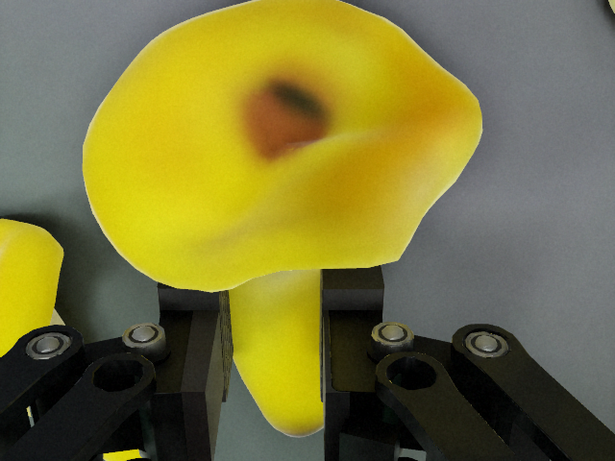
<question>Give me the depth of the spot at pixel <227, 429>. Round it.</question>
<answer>16 cm</answer>
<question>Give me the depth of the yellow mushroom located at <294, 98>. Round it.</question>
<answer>9 cm</answer>
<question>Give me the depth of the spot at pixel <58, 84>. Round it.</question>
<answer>13 cm</answer>
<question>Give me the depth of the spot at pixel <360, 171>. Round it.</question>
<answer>8 cm</answer>
